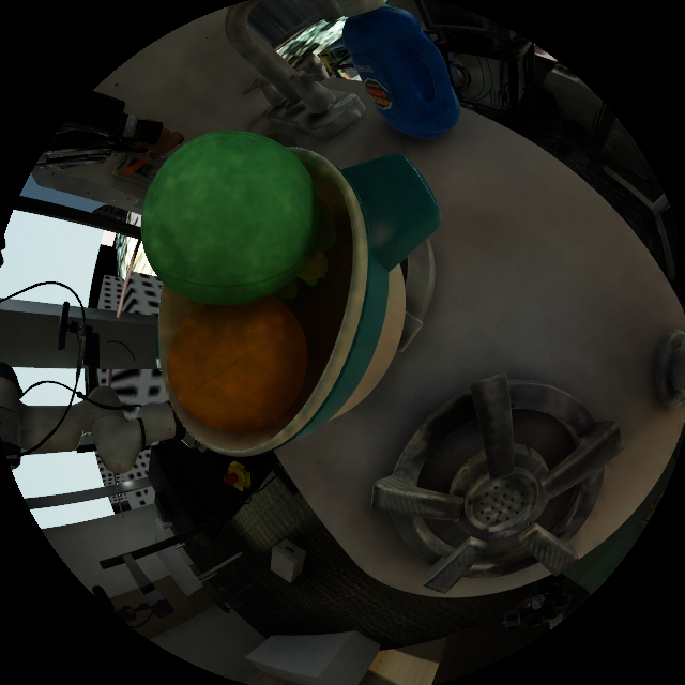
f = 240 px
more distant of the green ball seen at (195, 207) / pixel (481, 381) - Pixel (481, 381)
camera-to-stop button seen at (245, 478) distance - 601 millimetres
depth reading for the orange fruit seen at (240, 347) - 77 millimetres
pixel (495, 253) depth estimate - 110 millimetres
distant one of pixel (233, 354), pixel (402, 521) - Pixel (402, 521)
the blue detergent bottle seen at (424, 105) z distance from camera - 92 millimetres
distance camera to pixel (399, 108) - 102 millimetres
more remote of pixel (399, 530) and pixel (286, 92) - Pixel (286, 92)
